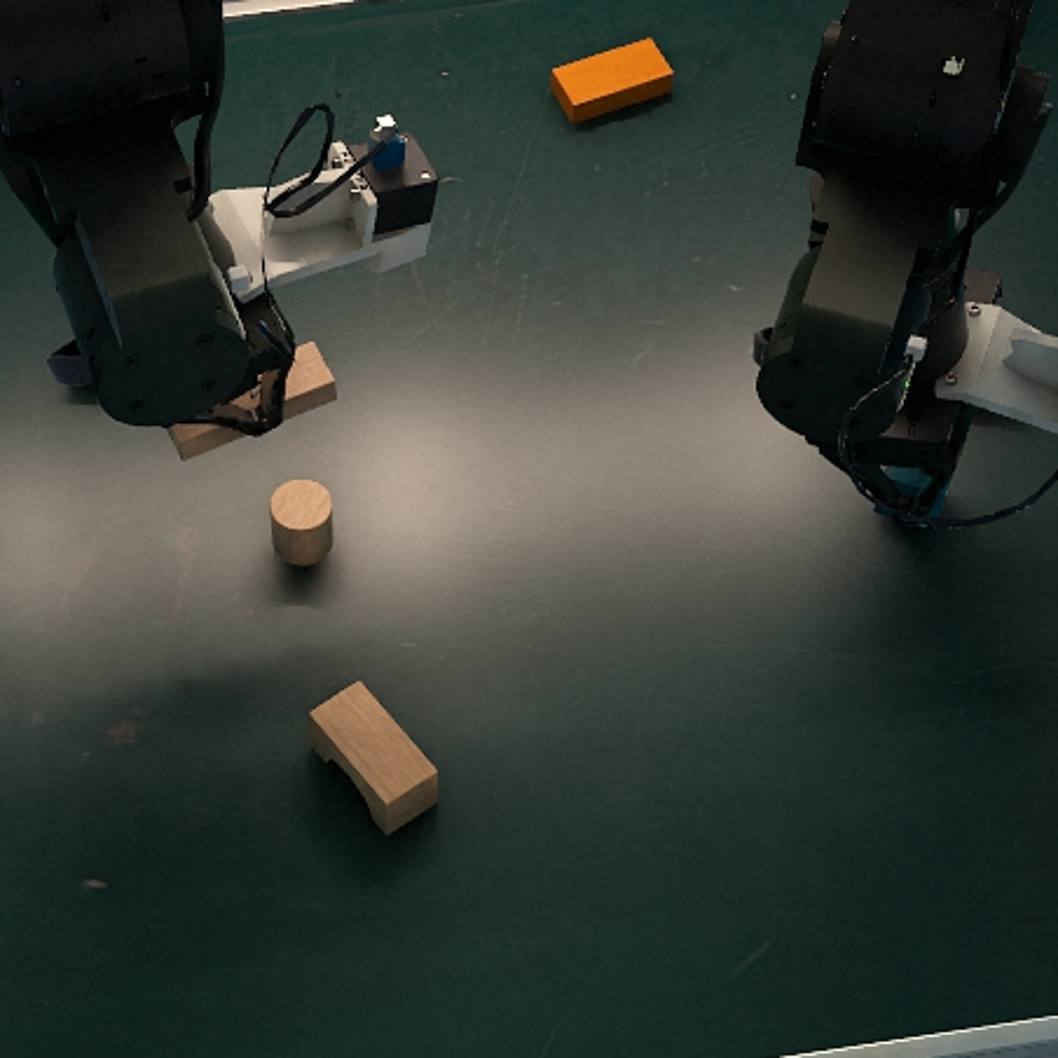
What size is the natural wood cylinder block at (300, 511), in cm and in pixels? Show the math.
True size ≈ 3.9 cm
Edges: (299, 480), (304, 563)
Apparent size = √((304 − 299)² + (563 − 480)²) = 83 px
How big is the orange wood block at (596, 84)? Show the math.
True size ≈ 6.1 cm
Edges: (557, 98), (666, 62)
Apparent size = √((666 − 557)² + (98 − 62)²) = 115 px
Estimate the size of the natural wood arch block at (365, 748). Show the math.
True size ≈ 6.5 cm
Edges: (327, 702), (421, 814)
Apparent size = √((421 − 327)² + (814 − 702)²) = 146 px
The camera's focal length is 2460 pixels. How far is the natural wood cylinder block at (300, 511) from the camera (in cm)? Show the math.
Depth = focal length × true size ÷ apparent size = 2460 × 3.9 ÷ 83 = 115.6 cm
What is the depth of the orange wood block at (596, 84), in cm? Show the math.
Depth = focal length × true size ÷ apparent size = 2460 × 6.1 ÷ 115 = 130.5 cm
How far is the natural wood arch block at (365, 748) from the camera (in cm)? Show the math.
Depth = focal length × true size ÷ apparent size = 2460 × 6.5 ÷ 146 = 109.5 cm
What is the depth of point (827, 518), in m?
1.171
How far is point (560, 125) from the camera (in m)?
1.296
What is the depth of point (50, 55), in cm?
82.8
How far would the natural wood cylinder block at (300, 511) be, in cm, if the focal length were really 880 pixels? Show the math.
Depth = focal length × true size ÷ apparent size = 880 × 3.9 ÷ 83 = 41.3 cm
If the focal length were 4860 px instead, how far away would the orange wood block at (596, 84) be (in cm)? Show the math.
Depth = focal length × true size ÷ apparent size = 4860 × 6.1 ÷ 115 = 257.8 cm
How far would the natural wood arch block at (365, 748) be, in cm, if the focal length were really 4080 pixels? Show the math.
Depth = focal length × true size ÷ apparent size = 4080 × 6.5 ÷ 146 = 181.6 cm
